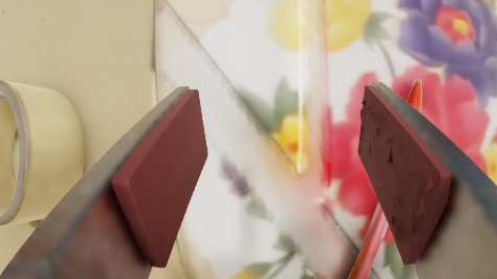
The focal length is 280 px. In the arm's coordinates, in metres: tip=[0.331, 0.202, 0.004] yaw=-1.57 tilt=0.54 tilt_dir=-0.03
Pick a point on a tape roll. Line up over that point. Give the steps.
Tape roll: at (27, 127)
Going straight down, the gripper lands at: (278, 137)
Error right in the picture ≈ -0.131 m
Error up in the picture ≈ 0.006 m
Picture right, in the arm's axes = (cos(yaw), sin(yaw)) = (cos(-1.57), sin(-1.57)) = (0.001, -1.000)
Picture up, in the arm's axes = (-sin(yaw), cos(yaw)) = (1.000, 0.001)
Move = error right × picture right + error up × picture up = -0.131 × (0.001, -1.000) + 0.006 × (1.000, 0.001) = (0.006, 0.131) m
Goal = tip + move = (0.331, 0.202) + (0.006, 0.131) = (0.337, 0.333) m
Distance to move = √(0.006² + 0.131²) = 0.131 m
Lined up already (within 0.02 m)? 0.131 ≥ 0.02, so no
